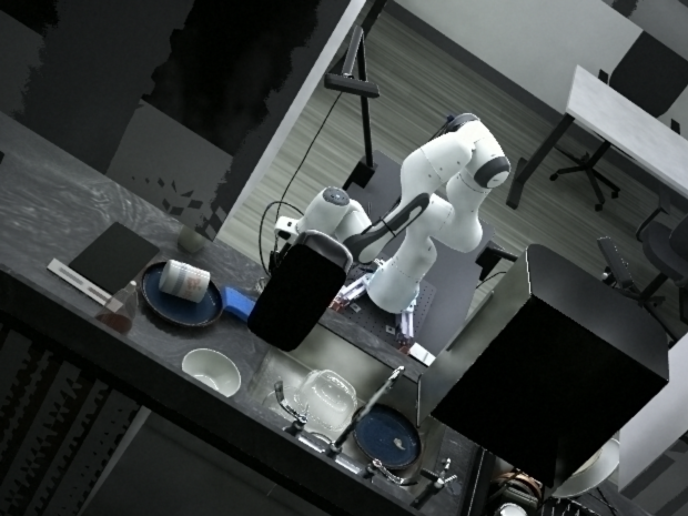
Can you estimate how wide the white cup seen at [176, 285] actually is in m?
It measures about 0.11 m.

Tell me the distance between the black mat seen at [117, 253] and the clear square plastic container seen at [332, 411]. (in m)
I'd say 0.69 m.

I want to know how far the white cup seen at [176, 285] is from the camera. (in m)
The white cup seen at [176, 285] sits about 2.34 m away.

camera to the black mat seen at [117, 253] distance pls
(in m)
Around 2.39 m.

